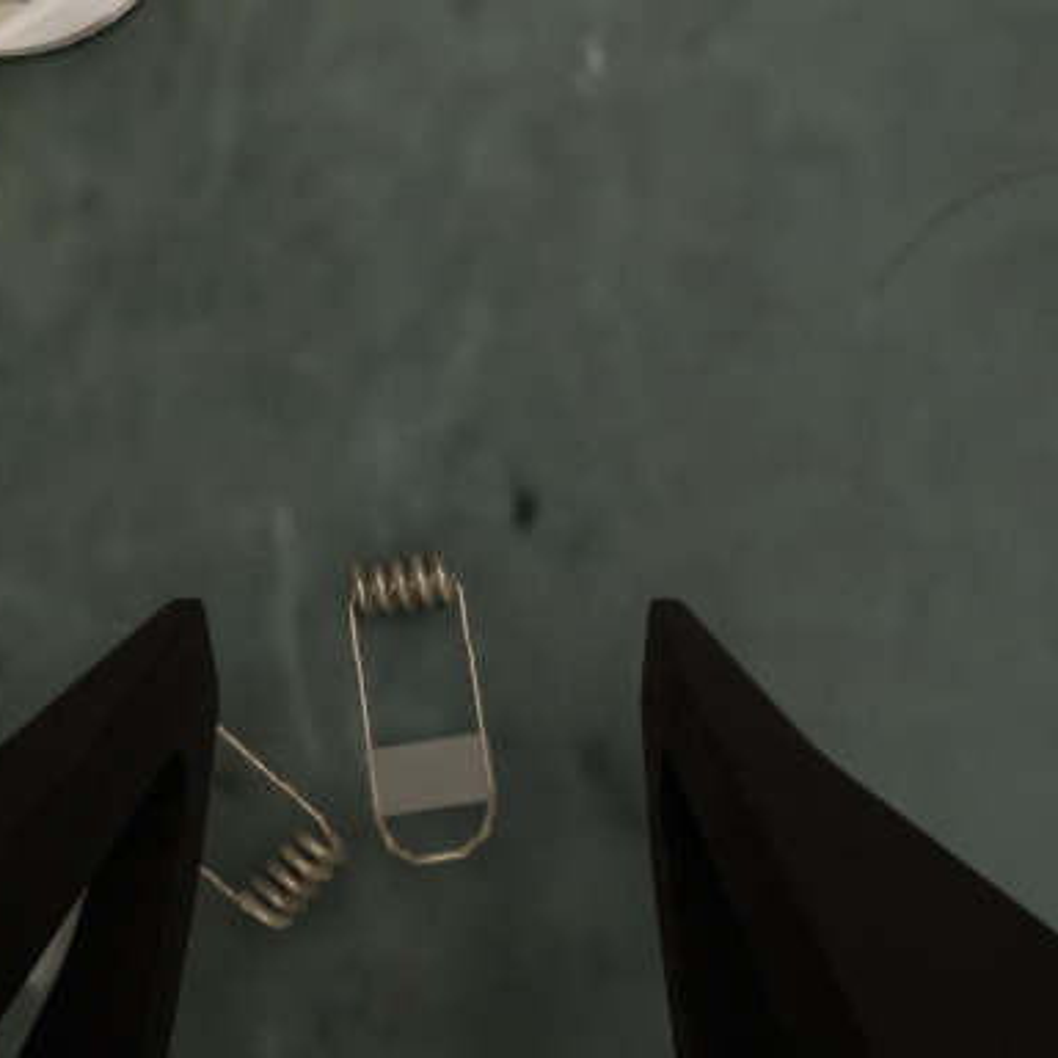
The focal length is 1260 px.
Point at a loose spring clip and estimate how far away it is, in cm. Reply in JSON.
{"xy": [417, 792], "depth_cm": 16.6}
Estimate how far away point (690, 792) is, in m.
0.10
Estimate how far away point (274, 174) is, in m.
0.18
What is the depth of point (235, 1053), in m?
0.17
